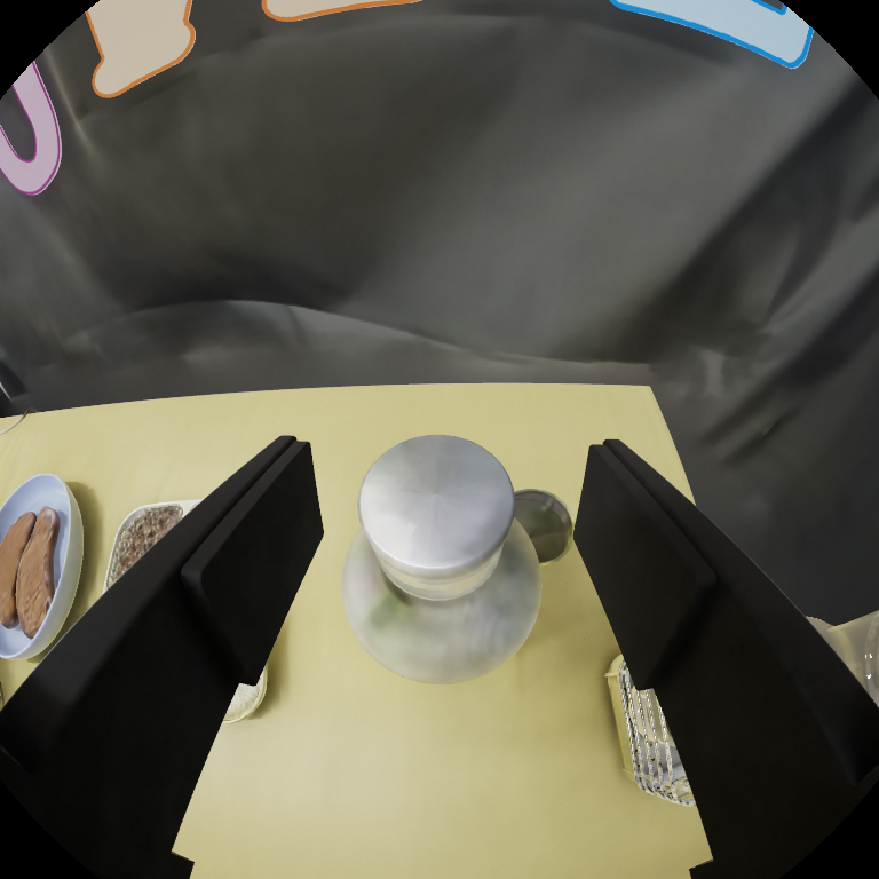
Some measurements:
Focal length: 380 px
**Question:** What movement along the gripper's own three axes takes its tips to the point at x=575, y=699? Answer in m. No need to be exact.
**Answer:** 0.08 m right, then 0.19 m down, then 0.06 m forward

**Question:** Is the point at x=414, y=425 on the gripper's right or left side?
**Answer:** left

**Question:** Are my fingertips within 0.1 m of the point at x=319, y=418? (Y/N)
**Answer:** N

**Question:** What distance separates the point at x=414, y=425 from the camera? Answer in m. No need to be exact.
**Answer:** about 0.33 m

